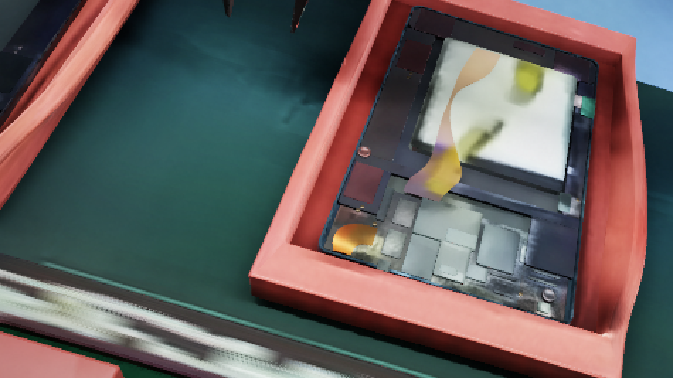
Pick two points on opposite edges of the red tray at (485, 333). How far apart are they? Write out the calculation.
True size ~ 24.3 cm
Edge pixels: (314, 127), (647, 226)
Size in pixels = sqrt((647 - 314)**2 + (226 - 127)**2) = 347 px
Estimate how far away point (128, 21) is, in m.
0.54
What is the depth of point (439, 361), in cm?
42.1
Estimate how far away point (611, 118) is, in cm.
56.1
